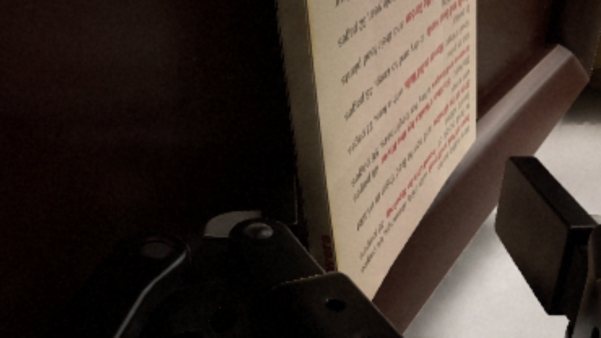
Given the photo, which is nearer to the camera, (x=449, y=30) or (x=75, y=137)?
(x=75, y=137)

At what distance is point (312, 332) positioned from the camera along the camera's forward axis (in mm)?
89

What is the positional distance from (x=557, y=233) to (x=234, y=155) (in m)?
0.07

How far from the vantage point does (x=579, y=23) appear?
1.450 ft

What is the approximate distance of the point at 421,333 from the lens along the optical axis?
392 millimetres

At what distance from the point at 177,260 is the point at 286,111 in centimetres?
7.0

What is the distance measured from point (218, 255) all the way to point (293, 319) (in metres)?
0.03

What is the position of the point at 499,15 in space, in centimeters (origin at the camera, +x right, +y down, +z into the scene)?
(9.8, -7.6, 33.3)

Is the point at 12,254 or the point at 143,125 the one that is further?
the point at 143,125

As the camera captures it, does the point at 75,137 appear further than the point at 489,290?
No

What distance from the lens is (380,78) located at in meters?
0.17

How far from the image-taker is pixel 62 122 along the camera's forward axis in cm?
10.8

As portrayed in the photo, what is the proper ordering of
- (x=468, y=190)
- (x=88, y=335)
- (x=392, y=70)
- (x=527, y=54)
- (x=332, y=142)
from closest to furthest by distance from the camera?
(x=88, y=335) < (x=332, y=142) < (x=392, y=70) < (x=468, y=190) < (x=527, y=54)

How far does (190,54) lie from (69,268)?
0.05 metres

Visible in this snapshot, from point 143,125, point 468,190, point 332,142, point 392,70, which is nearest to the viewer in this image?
point 143,125

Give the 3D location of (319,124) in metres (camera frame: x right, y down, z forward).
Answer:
(0.004, -0.010, 0.144)

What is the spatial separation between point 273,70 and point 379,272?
6.9cm

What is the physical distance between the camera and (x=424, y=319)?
404 millimetres

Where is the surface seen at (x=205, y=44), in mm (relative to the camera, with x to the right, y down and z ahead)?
(-20, -26, 136)

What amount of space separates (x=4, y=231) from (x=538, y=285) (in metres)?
0.11

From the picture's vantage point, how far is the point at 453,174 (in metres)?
0.27

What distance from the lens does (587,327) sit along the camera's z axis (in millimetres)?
110

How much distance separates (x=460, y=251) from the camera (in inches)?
10.08
